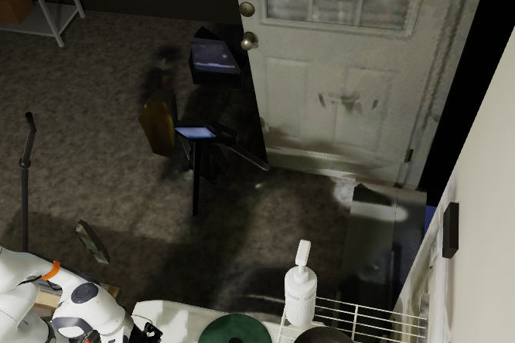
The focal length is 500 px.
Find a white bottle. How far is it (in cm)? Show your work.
Location: (301, 293)
Opposite edges: (285, 295), (316, 295)
Size in the image = 316 - 285 = 31 px
Actual size ≈ 7.3 cm
Distance from the camera = focal length × actual size / size in the image = 500 × 7.3 / 31 = 117.7 cm
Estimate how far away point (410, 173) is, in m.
2.87
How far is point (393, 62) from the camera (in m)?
2.28
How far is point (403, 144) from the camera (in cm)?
269.4
